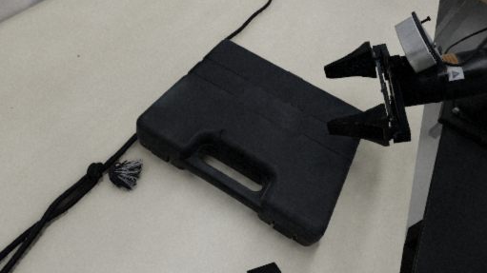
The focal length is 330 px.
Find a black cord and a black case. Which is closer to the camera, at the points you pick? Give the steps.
Black cord: pixel (124, 179), depth: about 40.2 cm
Black case: pixel (224, 104), depth: about 45.0 cm
Compare the depths: 40.2 < 45.0
Closer: black cord
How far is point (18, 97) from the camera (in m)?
0.452
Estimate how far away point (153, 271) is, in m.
0.356
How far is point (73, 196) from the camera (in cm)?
38.7
